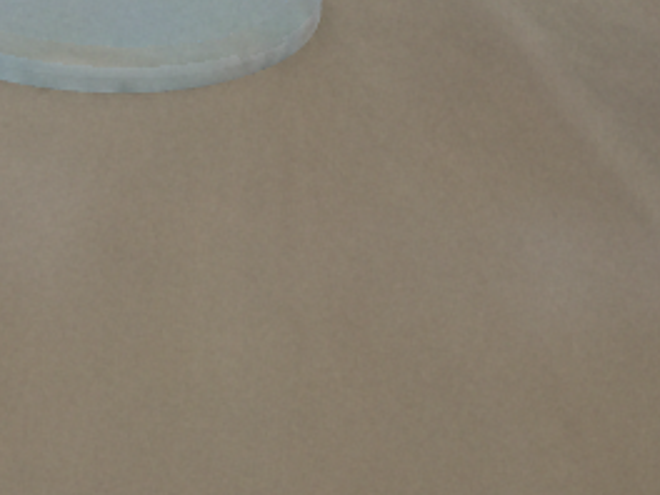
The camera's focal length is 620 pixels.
1. depth check: the surface at column 536, row 308 beyond the surface at column 471, row 26? (Y/N)
N
2. The surface at column 268, row 46 — depth (cm)?
8.7 cm
3. How far does the camera sit from the round disc at column 146, row 6 (cm)?
9.1 cm
4. How far away does the surface at column 31, row 341 sit from the point where this was shot (cm)?
5.1 cm
5. Tell me the distance between the camera and the surface at column 298, row 48. Answer in cm.
9.4 cm
6. Can you tell how far the surface at column 38, row 58 is from the camera (cm)?
7.2 cm
7. depth from camera for the surface at column 346, row 233
Answer in cm.
6.8 cm
